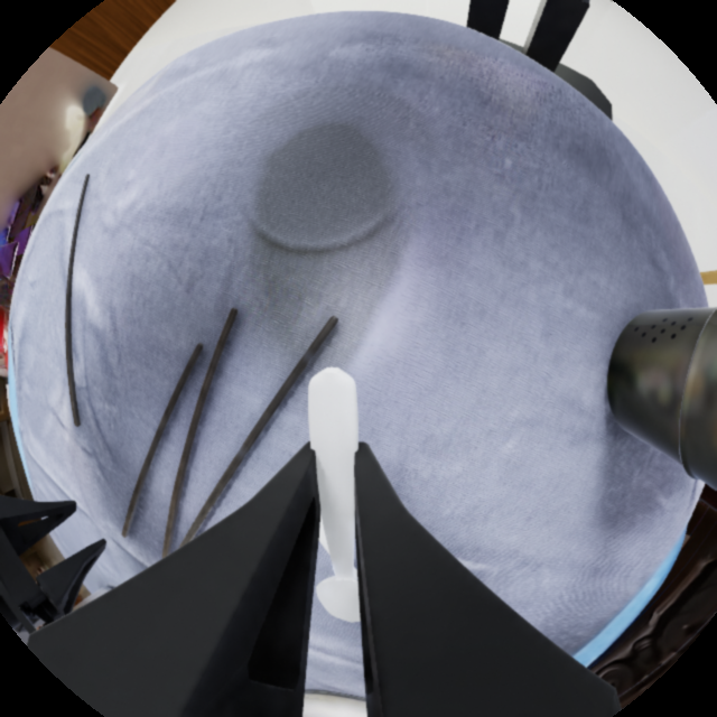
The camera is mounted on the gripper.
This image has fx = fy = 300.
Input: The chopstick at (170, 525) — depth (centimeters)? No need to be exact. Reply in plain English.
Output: About 19cm from the camera.
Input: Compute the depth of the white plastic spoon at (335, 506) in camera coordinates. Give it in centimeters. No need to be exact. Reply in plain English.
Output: 7cm from the camera.
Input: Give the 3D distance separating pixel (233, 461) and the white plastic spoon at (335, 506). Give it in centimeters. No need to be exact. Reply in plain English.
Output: It's about 12cm.
